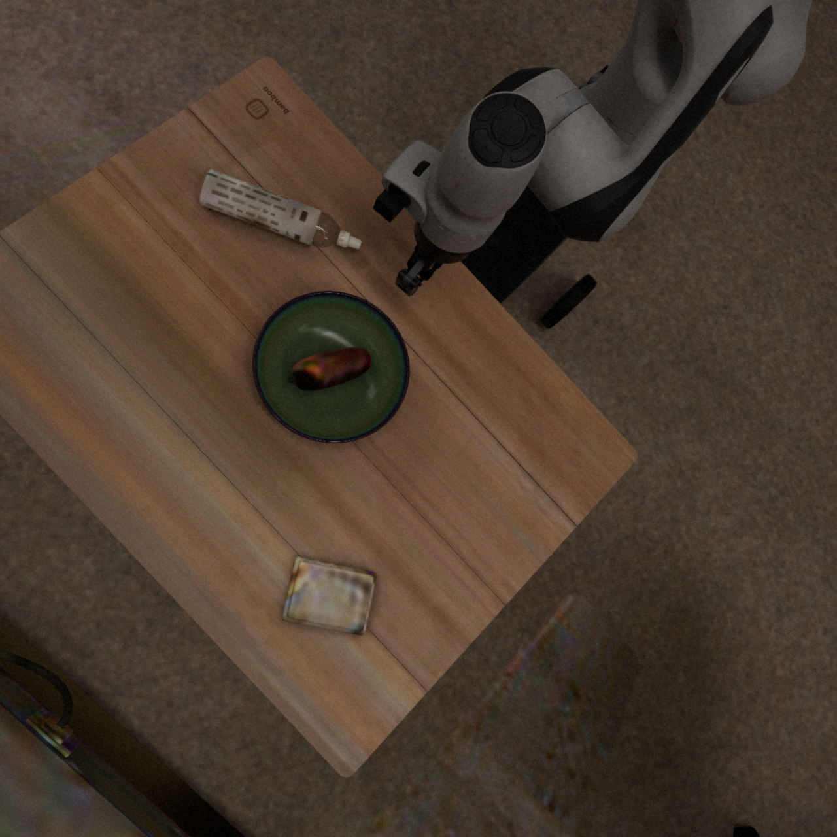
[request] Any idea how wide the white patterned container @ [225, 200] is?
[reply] 4.9 centimetres
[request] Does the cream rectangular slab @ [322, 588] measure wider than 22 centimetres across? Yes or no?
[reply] no
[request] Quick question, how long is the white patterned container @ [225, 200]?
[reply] 19.6 centimetres
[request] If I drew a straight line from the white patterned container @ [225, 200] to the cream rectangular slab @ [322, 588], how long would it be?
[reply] 52.2 centimetres
